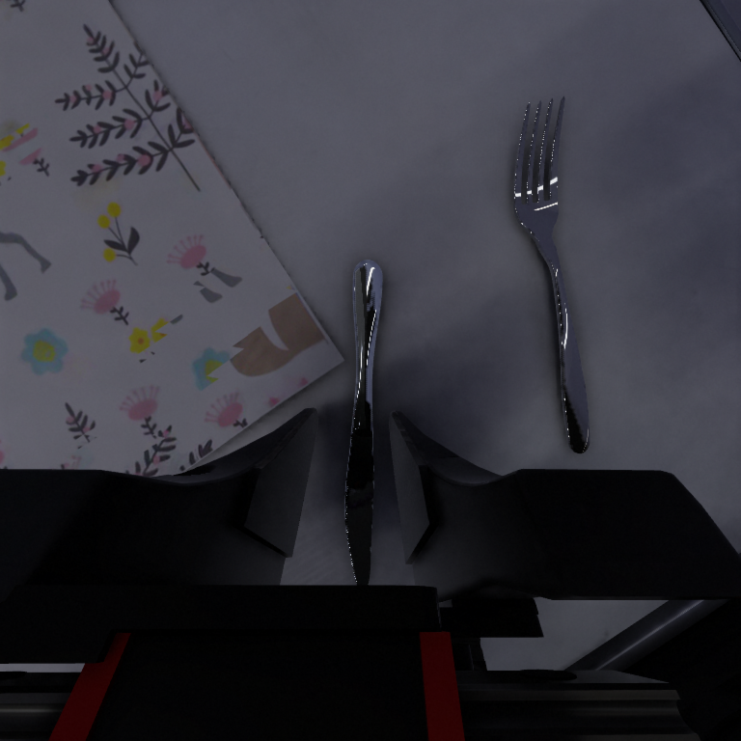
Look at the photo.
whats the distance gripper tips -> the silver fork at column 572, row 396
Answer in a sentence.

The distance separating the silver fork from the fingertips is 4.9in.

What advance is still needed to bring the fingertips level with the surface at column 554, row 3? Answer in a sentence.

To be level with the surface at column 554, row 3, the gripper must still advance 7.7in.

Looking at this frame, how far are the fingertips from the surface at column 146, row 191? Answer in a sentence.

The distance separating the surface at column 146, row 191 from the fingertips is 6.9in.

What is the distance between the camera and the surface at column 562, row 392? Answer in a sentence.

Measured from the camera, the surface at column 562, row 392 is 6.2in away.

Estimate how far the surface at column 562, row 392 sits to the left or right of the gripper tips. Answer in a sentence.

I need to move sideways to line up with the surface at column 562, row 392, and the move is 4.7in to the right.

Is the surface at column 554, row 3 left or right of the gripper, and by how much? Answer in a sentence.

To line the gripper up with the surface at column 554, row 3, it needs to move 4.8in to the right.

